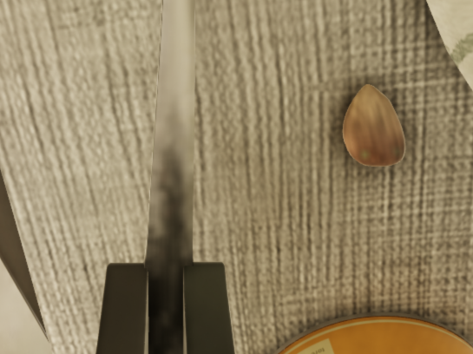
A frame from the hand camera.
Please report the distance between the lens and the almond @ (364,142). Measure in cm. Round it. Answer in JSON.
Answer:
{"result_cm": 15}
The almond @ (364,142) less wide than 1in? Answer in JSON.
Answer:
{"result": true}
